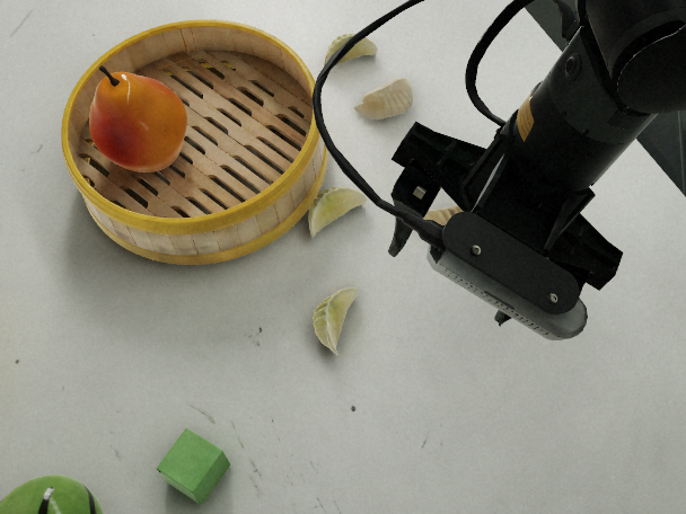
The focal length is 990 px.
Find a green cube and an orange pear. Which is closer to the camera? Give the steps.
Green cube: pixel (196, 471), depth ~ 69.8 cm
Orange pear: pixel (142, 120), depth ~ 79.4 cm
Comparison: 69.8 < 79.4
Closer to the camera: green cube
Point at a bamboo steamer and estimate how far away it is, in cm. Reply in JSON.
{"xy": [275, 61], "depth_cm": 90.6}
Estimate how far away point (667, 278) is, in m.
0.822
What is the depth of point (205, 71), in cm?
90.8
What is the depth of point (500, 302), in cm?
49.0
